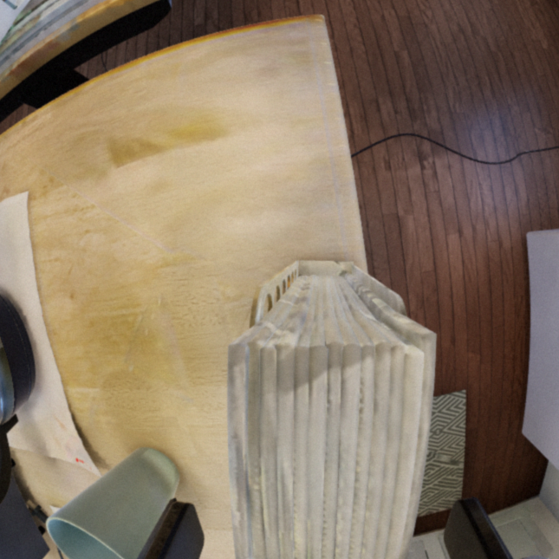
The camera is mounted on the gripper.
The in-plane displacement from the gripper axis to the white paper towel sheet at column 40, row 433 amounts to 13 inches to the left and 5 inches down.
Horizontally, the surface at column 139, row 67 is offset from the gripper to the left.
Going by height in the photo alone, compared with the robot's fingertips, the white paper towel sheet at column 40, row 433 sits higher.
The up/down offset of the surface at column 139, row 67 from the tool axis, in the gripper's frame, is 10 inches up.
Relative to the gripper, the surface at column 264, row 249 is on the left.
